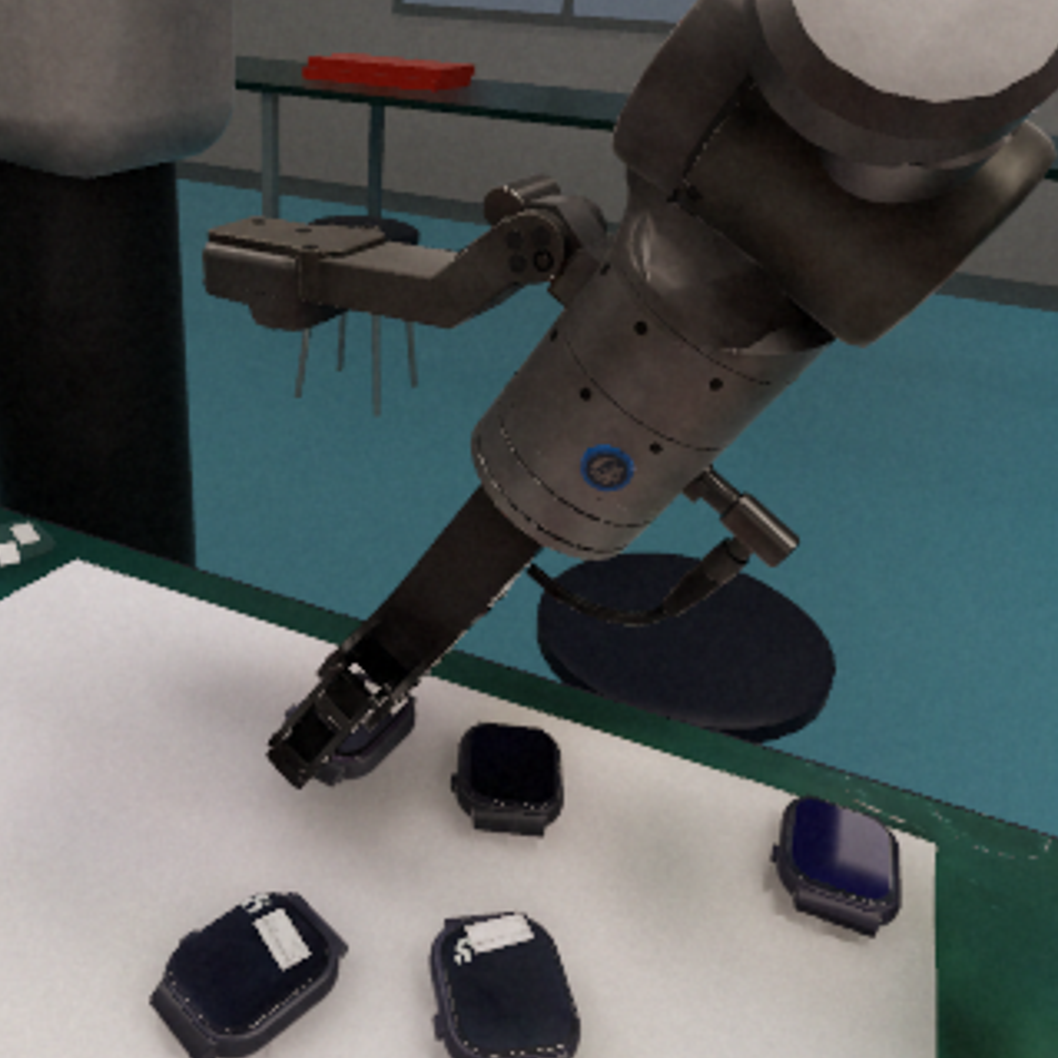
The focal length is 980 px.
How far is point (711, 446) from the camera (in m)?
0.25
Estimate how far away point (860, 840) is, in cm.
35.9
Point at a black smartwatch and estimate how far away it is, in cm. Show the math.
Pixel: (257, 956)
Edges: (209, 922), (288, 1027)
Apparent span = √((288 − 209)² + (1027 − 922)²) = 131 px
True span ≈ 4.1 cm
Depth = focal length × true span ÷ apparent span = 980 × 4.1 ÷ 131 = 30.7 cm
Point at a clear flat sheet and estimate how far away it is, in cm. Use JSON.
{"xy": [8, 552], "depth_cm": 52.4}
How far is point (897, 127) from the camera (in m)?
0.17
